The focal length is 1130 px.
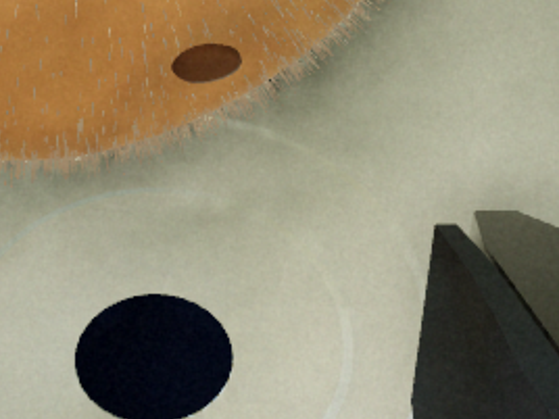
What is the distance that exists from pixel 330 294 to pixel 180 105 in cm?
4.9

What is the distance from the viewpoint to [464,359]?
9.1 centimetres

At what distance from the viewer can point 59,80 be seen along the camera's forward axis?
2.90 inches

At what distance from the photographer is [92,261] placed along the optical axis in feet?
0.39

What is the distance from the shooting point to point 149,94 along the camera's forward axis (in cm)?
7.8

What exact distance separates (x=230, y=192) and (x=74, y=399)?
33mm

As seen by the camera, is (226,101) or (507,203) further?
(507,203)

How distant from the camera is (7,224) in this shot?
4.54 inches

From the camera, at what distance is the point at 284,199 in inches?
4.62

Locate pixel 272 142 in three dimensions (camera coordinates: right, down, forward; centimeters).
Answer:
(-0.1, -0.7, 11.4)

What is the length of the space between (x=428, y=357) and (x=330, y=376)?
0.03 meters

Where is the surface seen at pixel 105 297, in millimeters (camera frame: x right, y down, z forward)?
(-19, 10, 122)

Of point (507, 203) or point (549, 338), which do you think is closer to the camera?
point (549, 338)

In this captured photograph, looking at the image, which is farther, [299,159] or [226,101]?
[299,159]

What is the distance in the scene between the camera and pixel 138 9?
2.80 inches

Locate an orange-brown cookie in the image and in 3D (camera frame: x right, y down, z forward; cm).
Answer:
(59, 30), at (-1.4, -1.1, 7.1)

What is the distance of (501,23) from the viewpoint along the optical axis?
0.358 feet

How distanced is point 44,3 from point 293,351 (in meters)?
0.07
